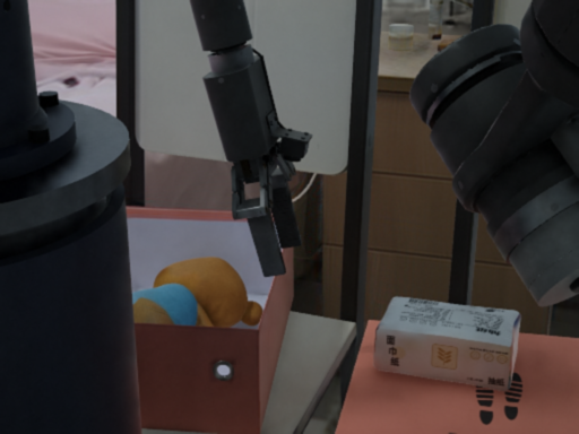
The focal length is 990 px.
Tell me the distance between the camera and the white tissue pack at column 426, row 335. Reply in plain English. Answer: In camera coordinates, the white tissue pack at column 426, row 335 has a depth of 0.982m.
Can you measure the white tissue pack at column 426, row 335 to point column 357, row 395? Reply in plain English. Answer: Measured point to point, the white tissue pack at column 426, row 335 and point column 357, row 395 are 0.090m apart.
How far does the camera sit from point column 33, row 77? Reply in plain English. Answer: The camera depth at point column 33, row 77 is 0.474m.
